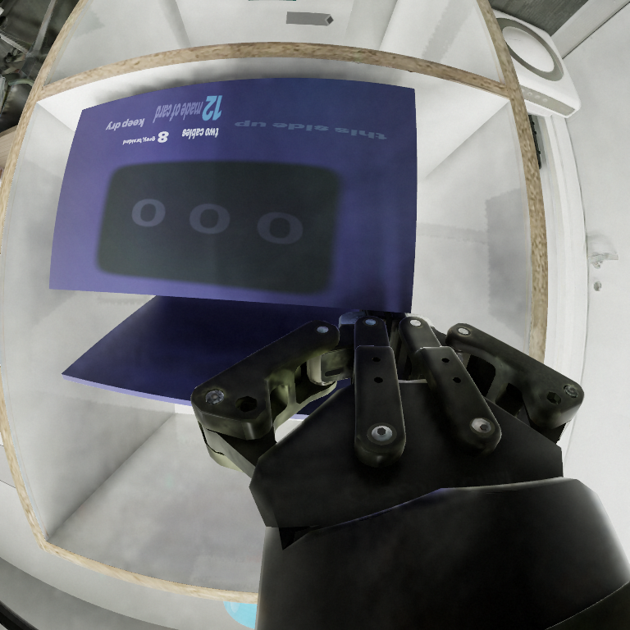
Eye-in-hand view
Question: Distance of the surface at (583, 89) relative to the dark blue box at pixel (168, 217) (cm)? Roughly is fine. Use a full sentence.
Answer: The distance of the dark blue box at pixel (168, 217) from the surface at (583, 89) is about 165 cm.

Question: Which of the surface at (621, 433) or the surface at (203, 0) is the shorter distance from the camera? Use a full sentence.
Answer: Depth-wise, of the surface at (621, 433) and the surface at (203, 0), the nearer is the surface at (203, 0).

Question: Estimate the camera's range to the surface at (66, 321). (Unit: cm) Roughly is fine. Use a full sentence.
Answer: The camera is separated from the surface at (66, 321) by 18 cm.

